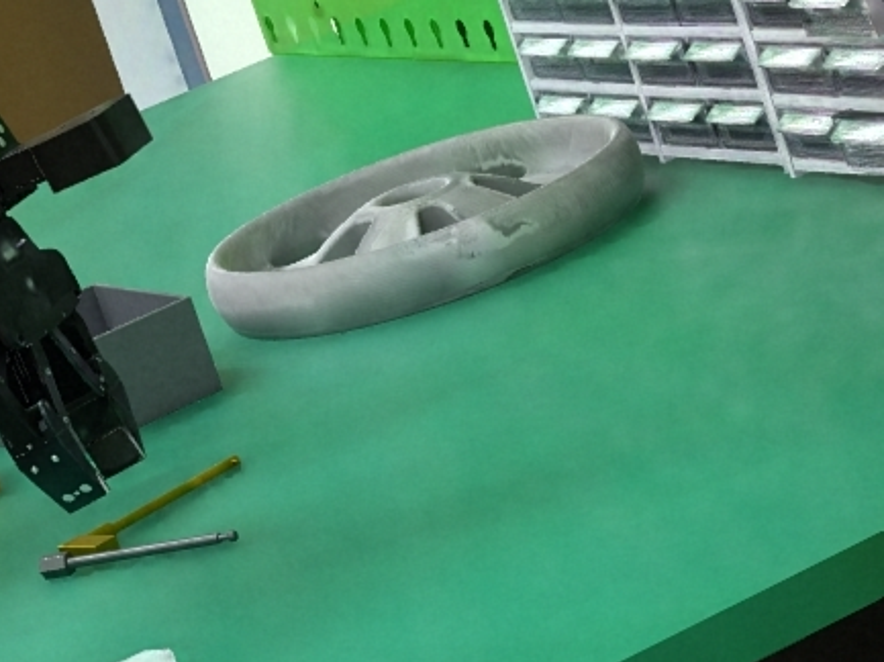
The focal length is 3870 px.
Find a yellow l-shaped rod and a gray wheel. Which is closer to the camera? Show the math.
Yellow l-shaped rod: pixel (99, 544), depth ~ 207.6 cm
Gray wheel: pixel (419, 252), depth ~ 236.4 cm
Compare the depths: 207.6 < 236.4
Closer: yellow l-shaped rod
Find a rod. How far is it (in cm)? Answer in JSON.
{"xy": [52, 564], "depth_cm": 207.4}
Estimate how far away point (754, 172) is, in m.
2.435
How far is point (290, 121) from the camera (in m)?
3.164
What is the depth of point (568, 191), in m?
2.389
